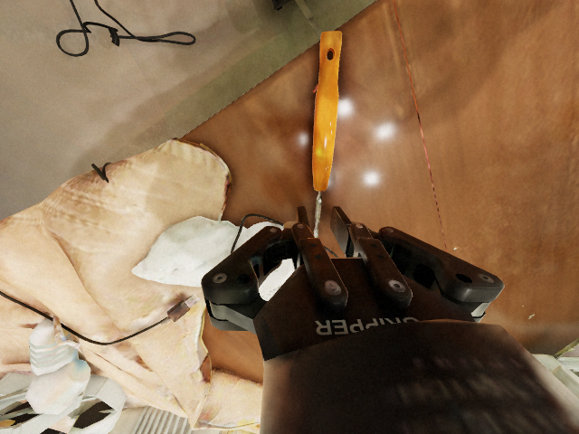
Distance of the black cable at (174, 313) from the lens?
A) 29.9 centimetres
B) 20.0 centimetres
B)
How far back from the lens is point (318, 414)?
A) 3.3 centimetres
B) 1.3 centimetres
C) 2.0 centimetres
A)
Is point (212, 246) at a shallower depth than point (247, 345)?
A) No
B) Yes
B)
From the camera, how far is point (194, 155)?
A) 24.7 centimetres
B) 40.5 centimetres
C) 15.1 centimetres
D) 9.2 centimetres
C)
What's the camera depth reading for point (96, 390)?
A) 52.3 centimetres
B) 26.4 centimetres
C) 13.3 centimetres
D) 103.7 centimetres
B)
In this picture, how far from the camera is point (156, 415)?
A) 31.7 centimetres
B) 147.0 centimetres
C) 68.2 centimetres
A)
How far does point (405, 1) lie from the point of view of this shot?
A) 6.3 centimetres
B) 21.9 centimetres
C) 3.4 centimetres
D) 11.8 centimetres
D)
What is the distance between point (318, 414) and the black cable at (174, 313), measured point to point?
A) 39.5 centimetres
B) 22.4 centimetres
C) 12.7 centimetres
B)
